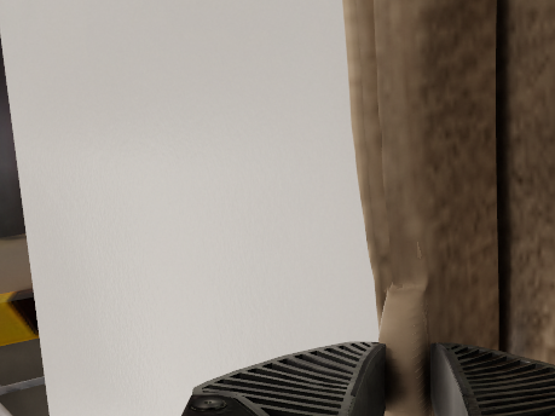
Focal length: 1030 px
camera range to point (113,374) ... 48.4 centimeters
Euclidean point (327,269)–point (90,200) ... 18.6 centimeters
farther from lens, point (90,200) or point (405,36) ... point (90,200)
